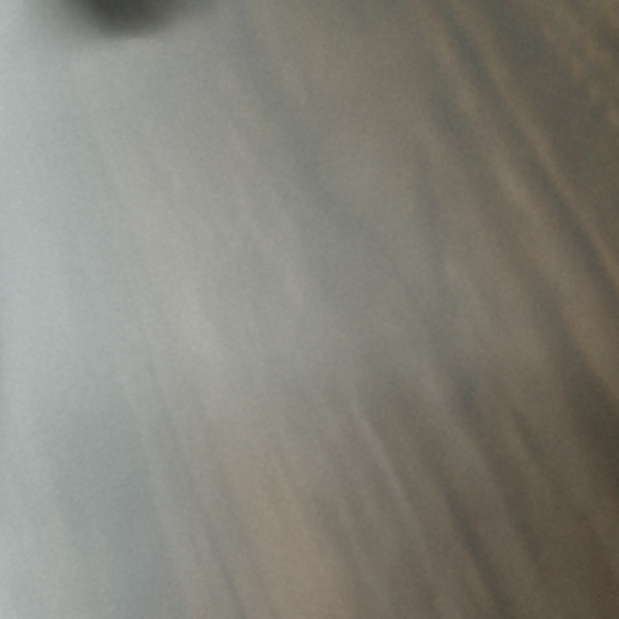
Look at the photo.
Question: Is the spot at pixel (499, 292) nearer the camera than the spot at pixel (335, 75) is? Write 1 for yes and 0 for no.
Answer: 1

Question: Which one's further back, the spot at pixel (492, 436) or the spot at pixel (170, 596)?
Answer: The spot at pixel (170, 596)

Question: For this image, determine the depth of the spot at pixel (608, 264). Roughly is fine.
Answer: 23 cm

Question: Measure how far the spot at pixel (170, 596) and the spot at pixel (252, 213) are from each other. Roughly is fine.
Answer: 9 cm

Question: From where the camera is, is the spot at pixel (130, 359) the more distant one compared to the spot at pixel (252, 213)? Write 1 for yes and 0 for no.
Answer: 1

